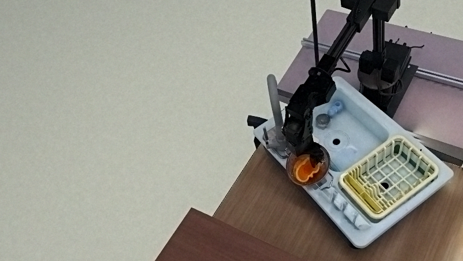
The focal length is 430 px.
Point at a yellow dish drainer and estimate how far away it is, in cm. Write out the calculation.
Location: (362, 199)
Opposite edges: (371, 152), (407, 199)
Size in pixels = sqrt((407 - 371)^2 + (199 - 152)^2) = 59 px
Physical size ≈ 13.2 cm
Depth = focal length * physical size / size in pixels = 430 * 13.2 / 59 = 96.2 cm
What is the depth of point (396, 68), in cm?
103.2
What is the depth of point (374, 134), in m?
1.050
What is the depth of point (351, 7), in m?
0.835
